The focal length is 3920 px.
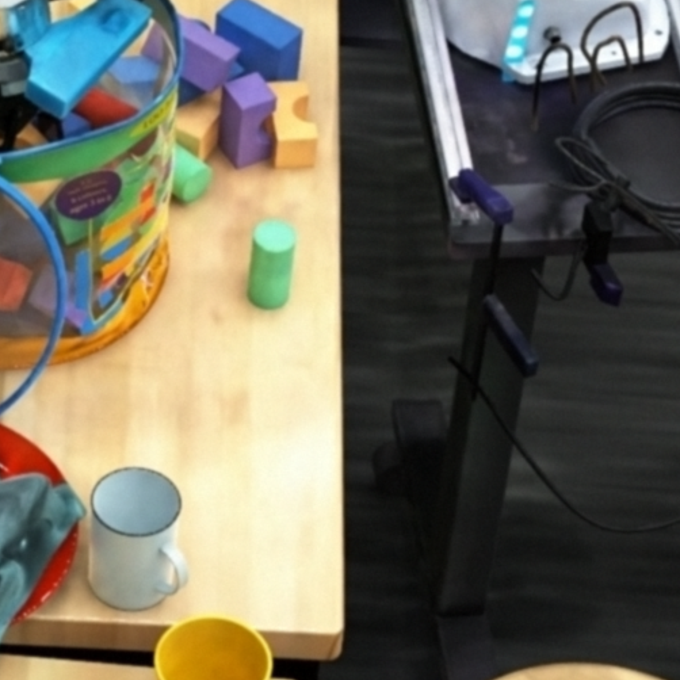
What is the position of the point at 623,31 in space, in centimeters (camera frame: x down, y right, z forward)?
(-29.4, 27.0, 374.0)

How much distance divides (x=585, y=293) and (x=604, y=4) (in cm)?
129.9

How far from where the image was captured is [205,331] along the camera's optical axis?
342.3 cm

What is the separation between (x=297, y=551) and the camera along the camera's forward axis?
326.1cm

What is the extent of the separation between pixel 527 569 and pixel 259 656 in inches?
62.75

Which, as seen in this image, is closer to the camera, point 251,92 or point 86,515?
point 86,515

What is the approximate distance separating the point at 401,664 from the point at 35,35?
1.513m

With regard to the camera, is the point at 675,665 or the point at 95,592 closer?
the point at 95,592

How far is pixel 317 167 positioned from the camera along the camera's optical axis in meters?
3.575

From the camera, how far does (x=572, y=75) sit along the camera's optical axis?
142.90 inches

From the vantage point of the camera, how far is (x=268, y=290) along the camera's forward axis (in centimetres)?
342.8

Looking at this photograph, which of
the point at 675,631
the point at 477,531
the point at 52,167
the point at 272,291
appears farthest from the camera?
the point at 675,631

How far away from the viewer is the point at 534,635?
4.571 meters

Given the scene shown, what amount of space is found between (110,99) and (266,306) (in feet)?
0.745

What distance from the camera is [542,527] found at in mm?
4690

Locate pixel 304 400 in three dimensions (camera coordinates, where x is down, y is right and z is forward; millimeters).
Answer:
(52, -31, 3378)

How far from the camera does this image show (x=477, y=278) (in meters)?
4.074
